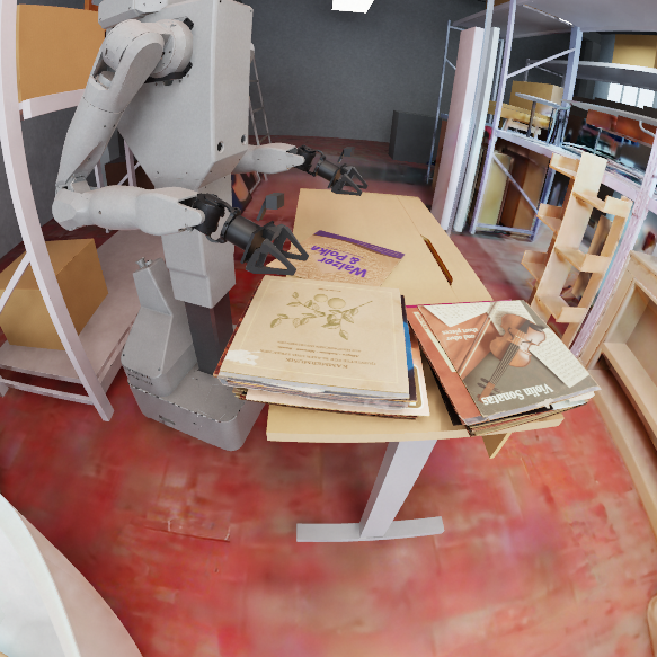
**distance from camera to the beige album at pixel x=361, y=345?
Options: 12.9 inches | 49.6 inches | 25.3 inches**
25.3 inches

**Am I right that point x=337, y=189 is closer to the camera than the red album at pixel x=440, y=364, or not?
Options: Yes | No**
No

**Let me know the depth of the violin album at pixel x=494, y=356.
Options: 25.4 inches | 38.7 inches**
25.4 inches

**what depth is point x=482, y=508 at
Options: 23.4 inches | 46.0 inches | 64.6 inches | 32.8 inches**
46.0 inches

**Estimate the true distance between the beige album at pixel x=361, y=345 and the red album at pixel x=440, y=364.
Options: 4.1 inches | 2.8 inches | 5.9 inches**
5.9 inches

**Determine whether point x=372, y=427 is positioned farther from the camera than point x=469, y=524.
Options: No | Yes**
No

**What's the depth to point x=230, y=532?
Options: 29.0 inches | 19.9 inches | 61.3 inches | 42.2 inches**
42.2 inches

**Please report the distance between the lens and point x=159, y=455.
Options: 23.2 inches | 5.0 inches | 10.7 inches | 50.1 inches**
50.1 inches

